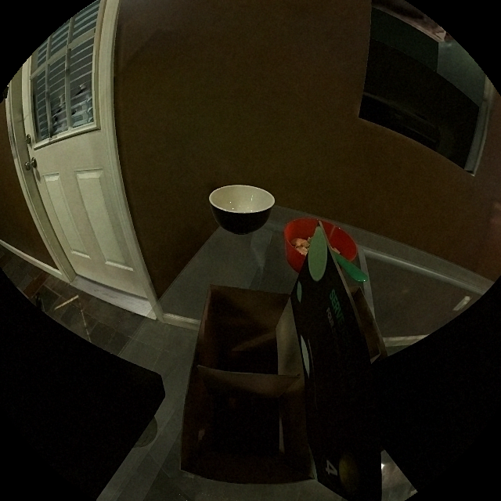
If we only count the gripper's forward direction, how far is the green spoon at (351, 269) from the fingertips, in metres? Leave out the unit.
0.167

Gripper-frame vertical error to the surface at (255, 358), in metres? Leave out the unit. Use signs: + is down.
+0.061

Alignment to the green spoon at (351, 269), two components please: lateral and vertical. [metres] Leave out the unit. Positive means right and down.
+0.124, -0.028

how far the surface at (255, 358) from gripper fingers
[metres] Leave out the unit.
0.143

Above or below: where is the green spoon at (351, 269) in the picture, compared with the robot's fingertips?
above

